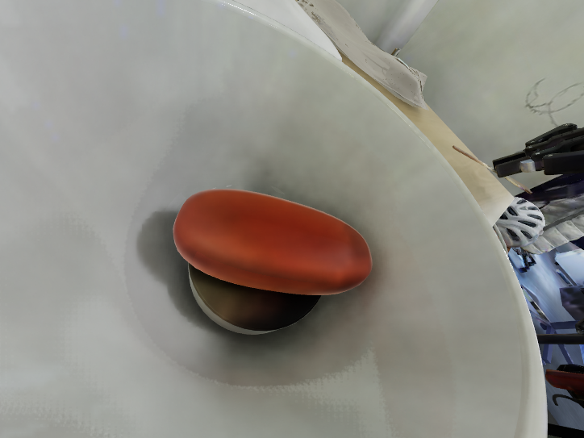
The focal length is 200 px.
How far is point (152,266) from where the picture was taken? Report lengths in centimeters. Answer in JSON. Answer: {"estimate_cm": 8.1}
closer one? point (389,194) / point (315,374)
Answer in JSON. Answer: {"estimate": "point (315,374)"}
Which one is closer up, point (359,269) or point (94,104)? Answer in JSON. Answer: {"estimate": "point (94,104)"}
What's the distance from my viewpoint to point (214,198)? Report lengths in centimeters. Answer in JSON. Answer: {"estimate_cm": 7.3}
What's the z-distance of point (349,276) from the camera? Report lengths in centimeters. Answer in JSON. Answer: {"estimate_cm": 7.9}
